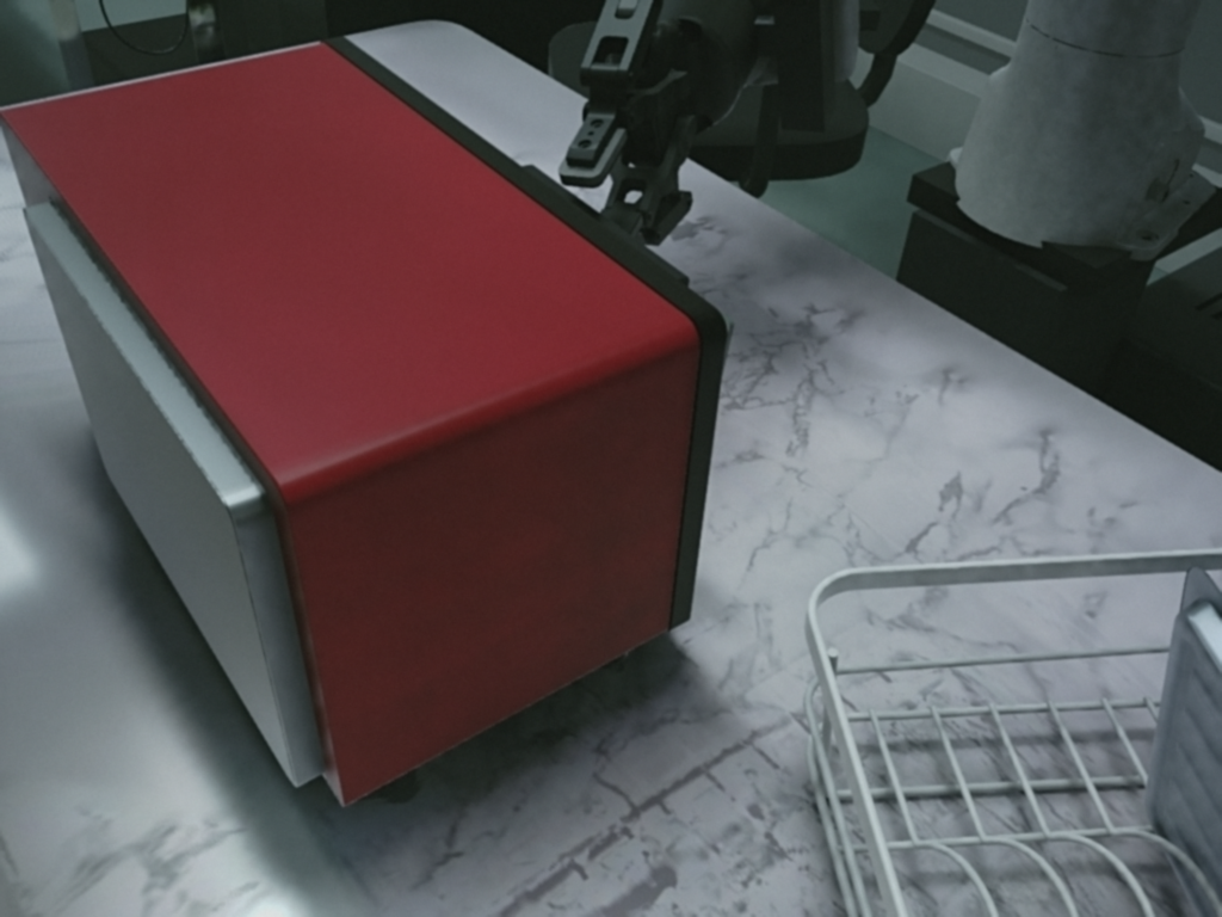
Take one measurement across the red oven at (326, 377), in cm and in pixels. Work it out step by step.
Physical span ≈ 26.0 cm
Endpoints: (117, 490), (613, 223)
Span in pixels = √((613 - 117)² + (490 - 223)²) = 563 px
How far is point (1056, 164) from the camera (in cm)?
82.6
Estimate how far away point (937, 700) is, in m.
0.547
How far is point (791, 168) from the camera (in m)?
1.629
